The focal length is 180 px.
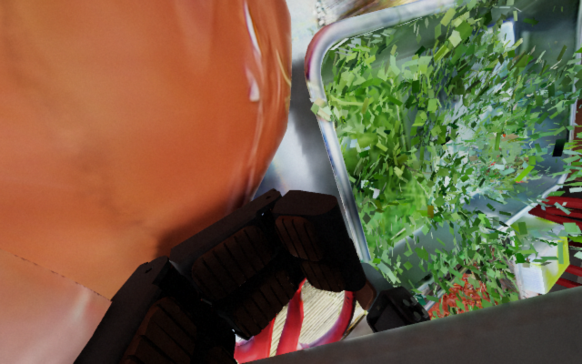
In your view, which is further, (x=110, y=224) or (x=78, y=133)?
(x=110, y=224)

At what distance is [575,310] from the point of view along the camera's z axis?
0.042 ft

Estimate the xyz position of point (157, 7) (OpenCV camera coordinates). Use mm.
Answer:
(-46, -60, 62)

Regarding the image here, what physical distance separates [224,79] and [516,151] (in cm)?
30.3

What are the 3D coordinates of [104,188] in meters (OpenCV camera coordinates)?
(-0.080, 0.003, 0.077)

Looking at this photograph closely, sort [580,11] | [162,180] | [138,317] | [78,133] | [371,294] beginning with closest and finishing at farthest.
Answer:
[138,317], [78,133], [162,180], [371,294], [580,11]

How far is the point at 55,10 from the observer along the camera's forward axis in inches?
2.00

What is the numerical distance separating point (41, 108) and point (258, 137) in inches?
3.17

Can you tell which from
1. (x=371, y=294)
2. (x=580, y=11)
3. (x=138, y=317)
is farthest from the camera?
(x=580, y=11)

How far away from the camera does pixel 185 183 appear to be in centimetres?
9.1

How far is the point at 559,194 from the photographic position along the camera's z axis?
0.161 metres

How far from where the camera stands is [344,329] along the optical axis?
13.2cm

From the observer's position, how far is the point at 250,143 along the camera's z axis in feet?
0.352

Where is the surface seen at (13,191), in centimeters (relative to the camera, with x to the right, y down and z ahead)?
(-10.8, 0.4, 7.0)

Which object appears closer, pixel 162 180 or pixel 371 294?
pixel 162 180

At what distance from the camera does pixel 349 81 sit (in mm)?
133

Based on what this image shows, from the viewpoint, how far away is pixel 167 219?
9.7 centimetres

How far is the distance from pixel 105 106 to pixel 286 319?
0.155 m

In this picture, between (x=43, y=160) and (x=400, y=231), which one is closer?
(x=43, y=160)

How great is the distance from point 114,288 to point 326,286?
4.95 inches

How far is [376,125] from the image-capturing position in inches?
7.24

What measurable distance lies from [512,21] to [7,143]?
45.6 cm

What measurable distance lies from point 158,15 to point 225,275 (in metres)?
0.092
